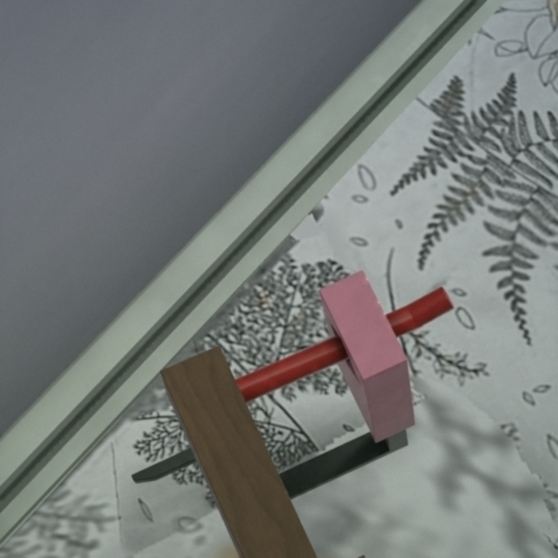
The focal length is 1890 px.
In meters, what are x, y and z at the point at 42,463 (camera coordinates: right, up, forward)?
(-0.081, -0.063, 0.647)

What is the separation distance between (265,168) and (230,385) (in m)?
0.222

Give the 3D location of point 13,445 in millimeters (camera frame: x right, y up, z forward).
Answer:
(-90, -56, 638)

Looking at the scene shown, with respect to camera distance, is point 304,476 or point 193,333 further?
point 193,333

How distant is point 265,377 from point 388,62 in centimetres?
25.2

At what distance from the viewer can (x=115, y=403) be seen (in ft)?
2.151

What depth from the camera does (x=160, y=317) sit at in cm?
65.4

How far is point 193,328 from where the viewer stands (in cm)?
66.5

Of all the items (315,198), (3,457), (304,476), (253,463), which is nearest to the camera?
(253,463)

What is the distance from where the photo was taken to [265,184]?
672 mm

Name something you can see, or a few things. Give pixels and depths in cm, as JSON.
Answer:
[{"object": "brown stand", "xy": [225, 448], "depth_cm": 45.6}]

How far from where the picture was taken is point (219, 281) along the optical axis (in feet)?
2.202

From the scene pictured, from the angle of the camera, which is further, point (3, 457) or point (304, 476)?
point (3, 457)

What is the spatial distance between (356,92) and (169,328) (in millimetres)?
110

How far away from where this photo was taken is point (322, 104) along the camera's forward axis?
0.684 metres

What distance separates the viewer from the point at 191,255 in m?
0.663

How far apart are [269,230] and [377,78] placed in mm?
68

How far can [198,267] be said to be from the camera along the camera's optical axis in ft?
2.168
